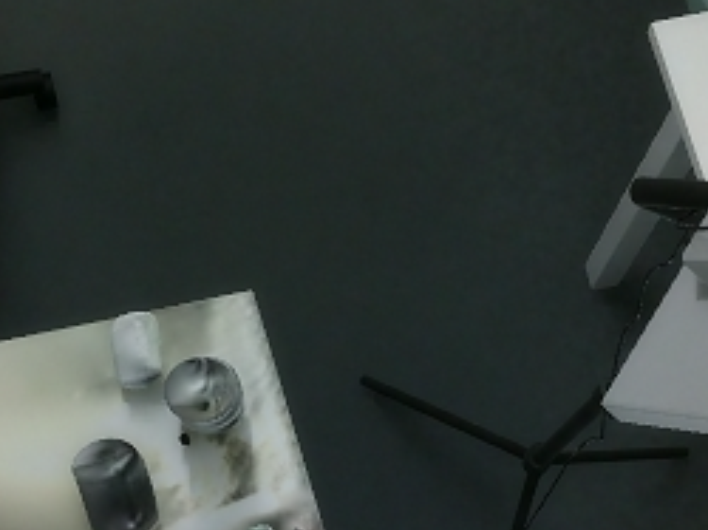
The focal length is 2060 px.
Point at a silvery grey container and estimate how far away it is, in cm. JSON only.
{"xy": [202, 395], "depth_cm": 195.1}
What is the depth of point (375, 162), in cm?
296.7
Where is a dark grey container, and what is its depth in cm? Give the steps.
Position in the image: (126, 494)
Opposite edges: (82, 502), (149, 479)
Span in the image = sqrt((149 - 82)^2 + (502 - 479)^2) = 71 px
Real span: about 7.0 cm
Depth = focal length * real span / span in the image = 2060 * 7.0 / 71 = 203.1 cm
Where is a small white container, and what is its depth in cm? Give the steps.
Position in the image: (143, 338)
Opposite edges: (135, 311), (135, 388)
Span in the image = 388 - 311 = 77 px
Real span: about 8.0 cm
Depth = focal length * real span / span in the image = 2060 * 8.0 / 77 = 214.0 cm
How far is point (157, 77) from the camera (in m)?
3.001
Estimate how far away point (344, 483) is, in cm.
281.6
